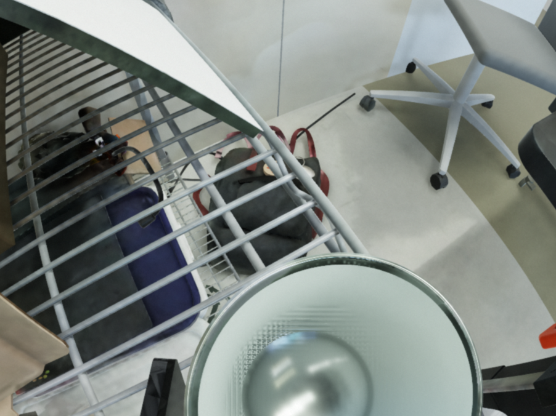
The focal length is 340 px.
The forward distance from the fingertips along the gripper's axis to point (335, 354) is 10 mm.
The straight-line distance between the gripper tips and point (48, 2) is 154 mm.
To be in line with point (335, 354), the fingertips should slide 16 mm to the right.
